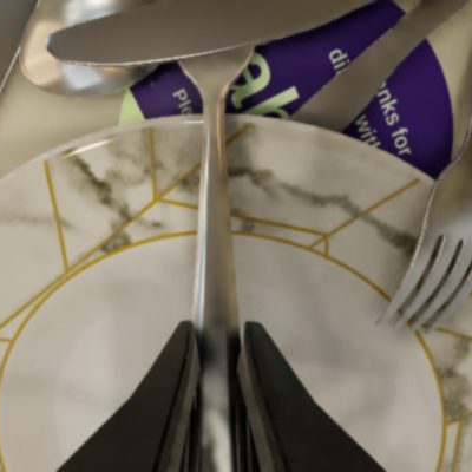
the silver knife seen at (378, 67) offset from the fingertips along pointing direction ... 6.9 centimetres
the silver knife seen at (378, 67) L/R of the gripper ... right
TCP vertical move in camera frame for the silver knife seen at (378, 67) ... up
